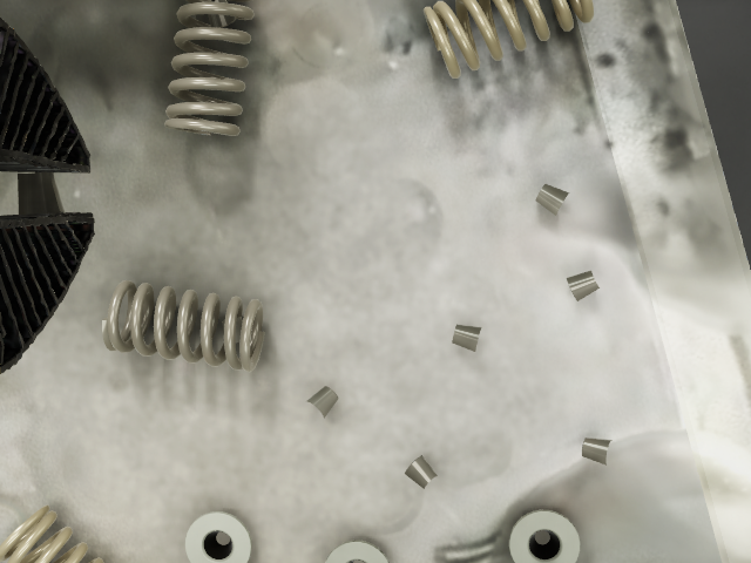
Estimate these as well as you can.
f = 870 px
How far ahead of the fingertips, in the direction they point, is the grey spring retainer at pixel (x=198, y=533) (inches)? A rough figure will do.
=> 5 inches.
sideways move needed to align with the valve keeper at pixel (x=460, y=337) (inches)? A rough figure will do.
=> Right: 4 inches.
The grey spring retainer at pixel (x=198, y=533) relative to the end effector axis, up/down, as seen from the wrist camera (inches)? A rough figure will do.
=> Down: 5 inches.
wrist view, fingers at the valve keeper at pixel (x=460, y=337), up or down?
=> Down.
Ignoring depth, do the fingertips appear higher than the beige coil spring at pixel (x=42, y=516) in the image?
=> Yes.
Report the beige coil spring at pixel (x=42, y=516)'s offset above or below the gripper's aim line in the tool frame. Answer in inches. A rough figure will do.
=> Down: 5 inches.
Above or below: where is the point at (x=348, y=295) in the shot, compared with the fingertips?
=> Below.
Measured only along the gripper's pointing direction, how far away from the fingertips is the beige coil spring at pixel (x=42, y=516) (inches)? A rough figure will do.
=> 5 inches.
